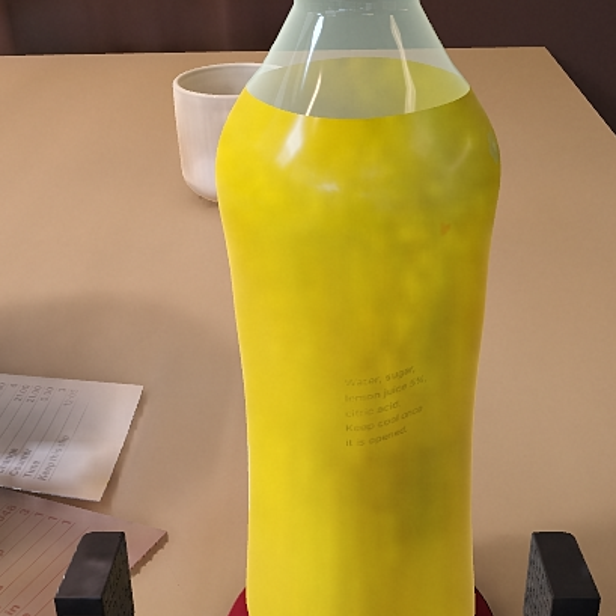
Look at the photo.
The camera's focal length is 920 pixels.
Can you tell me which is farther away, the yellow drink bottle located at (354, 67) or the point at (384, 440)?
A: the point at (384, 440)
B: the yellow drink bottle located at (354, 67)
A: the point at (384, 440)
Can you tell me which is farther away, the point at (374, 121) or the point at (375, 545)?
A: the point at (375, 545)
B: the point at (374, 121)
A: the point at (375, 545)
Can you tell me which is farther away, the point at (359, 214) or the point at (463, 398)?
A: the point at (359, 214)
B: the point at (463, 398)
B: the point at (463, 398)
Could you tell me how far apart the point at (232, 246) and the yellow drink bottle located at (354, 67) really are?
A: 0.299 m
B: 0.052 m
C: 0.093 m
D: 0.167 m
B: 0.052 m
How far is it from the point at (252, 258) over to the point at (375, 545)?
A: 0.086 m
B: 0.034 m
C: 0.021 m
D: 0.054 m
A: 0.086 m
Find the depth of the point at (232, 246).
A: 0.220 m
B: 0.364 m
A: 0.220 m
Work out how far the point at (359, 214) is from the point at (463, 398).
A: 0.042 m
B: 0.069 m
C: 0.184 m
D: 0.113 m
B: 0.069 m
